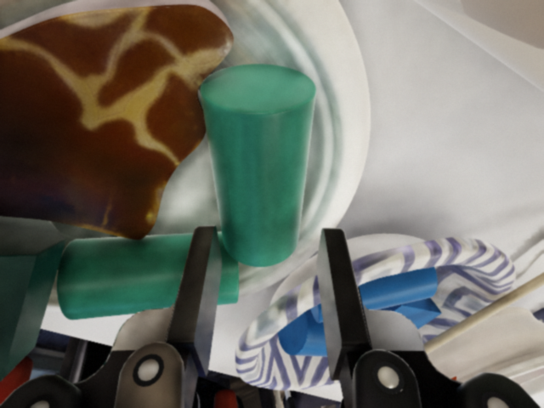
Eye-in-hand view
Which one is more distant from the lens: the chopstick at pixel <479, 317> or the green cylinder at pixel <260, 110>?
the chopstick
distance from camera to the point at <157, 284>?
107 mm
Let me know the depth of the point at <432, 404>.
60 mm
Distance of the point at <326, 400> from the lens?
1419 mm
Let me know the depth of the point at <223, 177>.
84 mm
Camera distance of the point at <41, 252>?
85 mm
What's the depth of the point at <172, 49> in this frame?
69 mm
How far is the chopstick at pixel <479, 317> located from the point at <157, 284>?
156 mm
